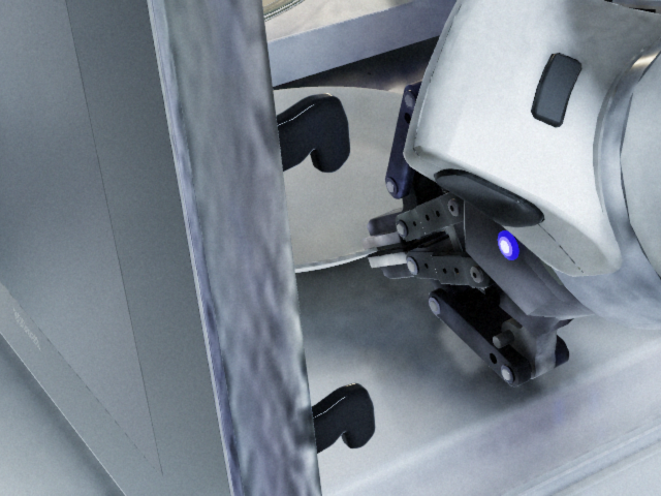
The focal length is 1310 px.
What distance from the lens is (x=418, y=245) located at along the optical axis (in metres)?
0.55

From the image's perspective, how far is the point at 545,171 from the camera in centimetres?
36.3

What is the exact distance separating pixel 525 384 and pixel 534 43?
7.25 inches

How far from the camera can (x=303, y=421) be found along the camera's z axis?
0.35m

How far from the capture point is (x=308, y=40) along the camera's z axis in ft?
2.42

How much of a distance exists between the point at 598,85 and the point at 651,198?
41 millimetres

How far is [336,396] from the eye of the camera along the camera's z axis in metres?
0.37

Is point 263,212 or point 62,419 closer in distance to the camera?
point 263,212

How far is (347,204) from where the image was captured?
63.2cm

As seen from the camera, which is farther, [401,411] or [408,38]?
[408,38]

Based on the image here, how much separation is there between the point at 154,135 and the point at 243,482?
0.10 m

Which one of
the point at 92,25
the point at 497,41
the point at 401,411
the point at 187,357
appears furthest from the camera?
the point at 401,411

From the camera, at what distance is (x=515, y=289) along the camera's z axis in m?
0.44

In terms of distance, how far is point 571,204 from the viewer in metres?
0.36

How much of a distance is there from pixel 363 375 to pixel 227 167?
23.5 centimetres

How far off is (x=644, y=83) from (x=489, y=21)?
0.05 metres

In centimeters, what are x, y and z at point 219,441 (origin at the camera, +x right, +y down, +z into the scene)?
(-2.9, 5.1, 34.2)

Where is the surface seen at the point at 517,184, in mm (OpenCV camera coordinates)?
(52, -18, 361)

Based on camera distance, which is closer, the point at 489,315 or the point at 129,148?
the point at 129,148

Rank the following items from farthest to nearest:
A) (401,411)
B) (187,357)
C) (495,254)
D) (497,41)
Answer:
(401,411) → (495,254) → (497,41) → (187,357)

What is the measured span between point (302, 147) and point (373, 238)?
0.24 m

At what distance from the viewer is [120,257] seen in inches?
14.21

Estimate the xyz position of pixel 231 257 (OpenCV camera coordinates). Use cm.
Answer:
(-2.4, 0.2, 31.9)
